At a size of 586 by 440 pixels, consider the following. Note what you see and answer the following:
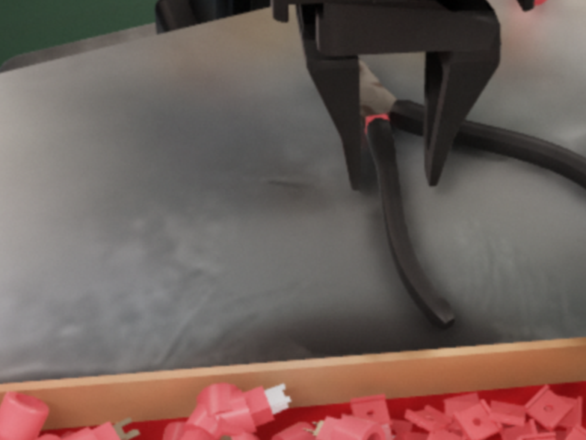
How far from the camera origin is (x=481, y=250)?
2.187 ft

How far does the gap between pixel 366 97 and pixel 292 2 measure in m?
0.119

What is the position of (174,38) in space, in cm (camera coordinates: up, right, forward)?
(8.6, -5.6, 73.7)

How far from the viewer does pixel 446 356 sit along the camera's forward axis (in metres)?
0.594

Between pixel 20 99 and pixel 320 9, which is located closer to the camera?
pixel 320 9

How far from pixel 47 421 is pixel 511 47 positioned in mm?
287

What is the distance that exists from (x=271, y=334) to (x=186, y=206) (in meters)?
0.075

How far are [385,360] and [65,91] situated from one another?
218 millimetres

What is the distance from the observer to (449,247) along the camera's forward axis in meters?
0.667

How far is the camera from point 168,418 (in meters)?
0.611

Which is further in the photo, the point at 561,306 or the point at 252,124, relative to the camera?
the point at 252,124

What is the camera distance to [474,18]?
605mm

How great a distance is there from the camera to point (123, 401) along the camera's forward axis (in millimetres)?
595

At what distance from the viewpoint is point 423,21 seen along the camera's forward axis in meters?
0.605

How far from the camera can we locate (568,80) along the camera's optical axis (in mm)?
725

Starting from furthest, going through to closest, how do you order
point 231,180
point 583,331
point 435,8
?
point 231,180
point 583,331
point 435,8

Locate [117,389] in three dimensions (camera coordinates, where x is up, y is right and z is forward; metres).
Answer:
(-0.063, -0.066, 0.587)
